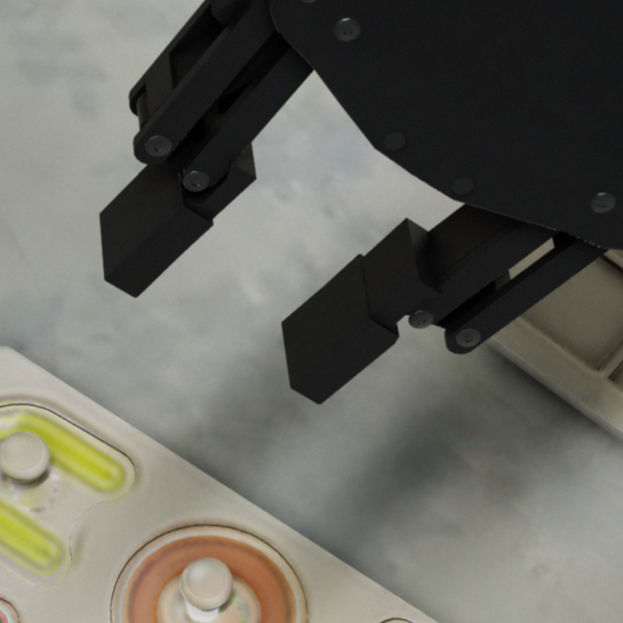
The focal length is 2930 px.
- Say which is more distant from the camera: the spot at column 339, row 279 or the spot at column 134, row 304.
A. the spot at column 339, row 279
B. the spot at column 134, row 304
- B. the spot at column 134, row 304
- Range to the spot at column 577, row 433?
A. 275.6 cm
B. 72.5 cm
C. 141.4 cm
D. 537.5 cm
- B. 72.5 cm
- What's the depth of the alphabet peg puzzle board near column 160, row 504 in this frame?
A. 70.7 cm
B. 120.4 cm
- A. 70.7 cm
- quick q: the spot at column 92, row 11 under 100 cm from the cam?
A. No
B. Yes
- B. Yes
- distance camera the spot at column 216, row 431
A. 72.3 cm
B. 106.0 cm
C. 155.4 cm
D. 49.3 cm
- A. 72.3 cm
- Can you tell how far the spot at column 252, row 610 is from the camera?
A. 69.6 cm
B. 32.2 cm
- A. 69.6 cm
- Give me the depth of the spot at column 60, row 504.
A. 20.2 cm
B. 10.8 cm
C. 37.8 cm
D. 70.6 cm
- D. 70.6 cm
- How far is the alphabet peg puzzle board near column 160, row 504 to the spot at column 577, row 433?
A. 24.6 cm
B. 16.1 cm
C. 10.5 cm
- C. 10.5 cm
